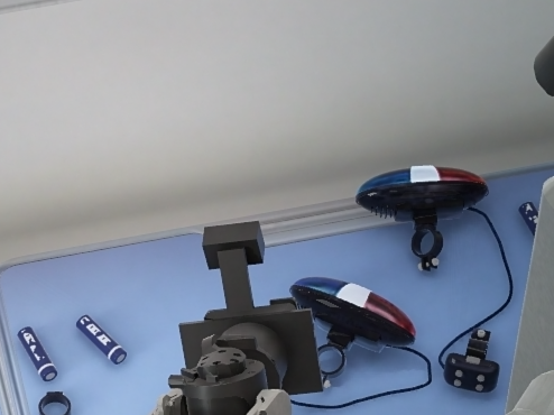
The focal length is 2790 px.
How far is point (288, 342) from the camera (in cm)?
211.2
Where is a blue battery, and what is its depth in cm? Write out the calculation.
Location: (118, 354)
Edges: (79, 318), (123, 360)
Span in pixels = √((123 - 79)² + (360 - 318)²) = 61 px
True span ≈ 5.1 cm
Depth = focal length · true span / span in pixels = 2790 · 5.1 / 61 = 233.3 cm
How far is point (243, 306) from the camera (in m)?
2.095
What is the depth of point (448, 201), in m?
2.305
